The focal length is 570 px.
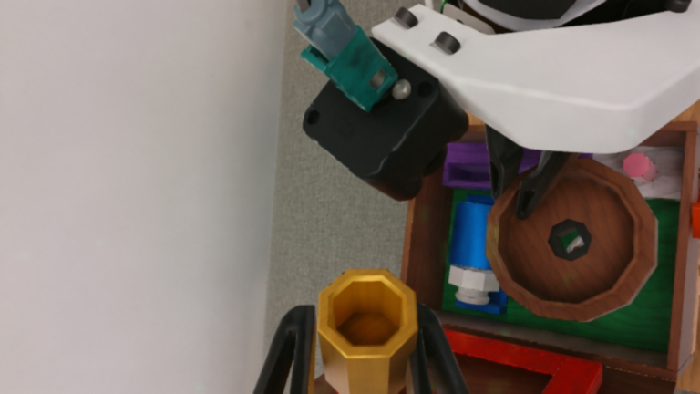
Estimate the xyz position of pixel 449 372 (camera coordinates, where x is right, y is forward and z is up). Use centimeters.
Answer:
(1.5, 8.7, -2.6)

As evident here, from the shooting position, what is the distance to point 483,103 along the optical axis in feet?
0.437

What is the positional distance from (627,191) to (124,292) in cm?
57.3

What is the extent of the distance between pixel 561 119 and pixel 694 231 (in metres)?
0.143

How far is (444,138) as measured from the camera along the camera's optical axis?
14.9 centimetres

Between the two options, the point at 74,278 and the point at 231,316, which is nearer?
the point at 74,278

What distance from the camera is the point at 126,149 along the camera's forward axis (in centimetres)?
65.1

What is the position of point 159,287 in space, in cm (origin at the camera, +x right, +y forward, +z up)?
(-22.9, 68.9, -10.9)

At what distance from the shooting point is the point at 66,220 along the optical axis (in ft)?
1.957

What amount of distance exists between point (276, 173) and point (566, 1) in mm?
514

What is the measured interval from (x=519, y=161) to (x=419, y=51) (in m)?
0.120

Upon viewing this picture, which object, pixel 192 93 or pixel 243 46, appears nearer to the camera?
pixel 192 93

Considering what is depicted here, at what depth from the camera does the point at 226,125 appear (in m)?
0.773

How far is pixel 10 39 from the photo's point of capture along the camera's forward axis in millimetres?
549

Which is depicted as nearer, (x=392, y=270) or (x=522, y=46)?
(x=522, y=46)

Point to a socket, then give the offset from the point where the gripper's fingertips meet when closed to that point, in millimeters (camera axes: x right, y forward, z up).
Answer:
[369, 336], offset (0, -4, -6)

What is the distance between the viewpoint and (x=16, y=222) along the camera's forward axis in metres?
0.556

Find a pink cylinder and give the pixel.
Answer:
[638, 170]

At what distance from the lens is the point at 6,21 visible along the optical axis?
0.546 metres
